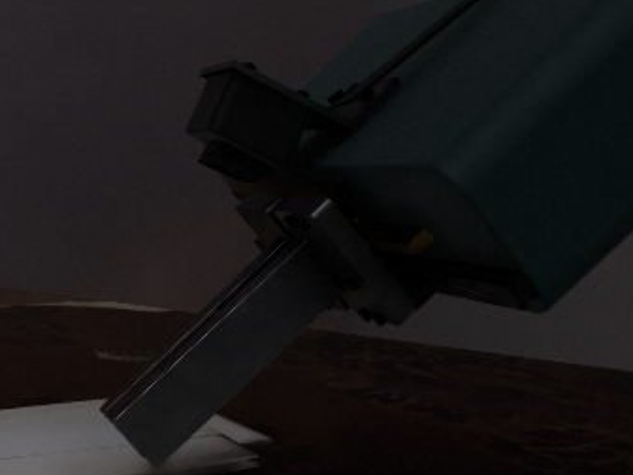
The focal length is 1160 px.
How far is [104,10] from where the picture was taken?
1.054 meters

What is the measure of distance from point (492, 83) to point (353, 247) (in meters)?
0.052

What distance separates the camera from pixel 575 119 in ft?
0.829

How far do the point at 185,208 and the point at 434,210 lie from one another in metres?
1.093

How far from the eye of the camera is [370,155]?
28.0 cm

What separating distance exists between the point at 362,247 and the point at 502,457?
0.173 m

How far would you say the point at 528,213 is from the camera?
250 mm

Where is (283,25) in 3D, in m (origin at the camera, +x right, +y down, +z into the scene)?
(-0.049, -0.302, 1.689)

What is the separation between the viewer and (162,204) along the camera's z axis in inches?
49.74

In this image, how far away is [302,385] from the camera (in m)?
0.496

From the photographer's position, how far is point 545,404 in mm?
498

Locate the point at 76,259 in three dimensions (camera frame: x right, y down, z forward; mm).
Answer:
(-218, 19, 1047)

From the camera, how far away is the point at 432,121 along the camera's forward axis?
0.885ft

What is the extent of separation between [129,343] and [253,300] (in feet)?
0.820

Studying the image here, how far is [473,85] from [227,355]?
9.0 cm

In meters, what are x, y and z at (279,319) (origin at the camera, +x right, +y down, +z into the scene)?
(-0.009, 0.021, 0.302)

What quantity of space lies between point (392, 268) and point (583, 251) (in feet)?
0.171

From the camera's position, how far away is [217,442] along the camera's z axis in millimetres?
339
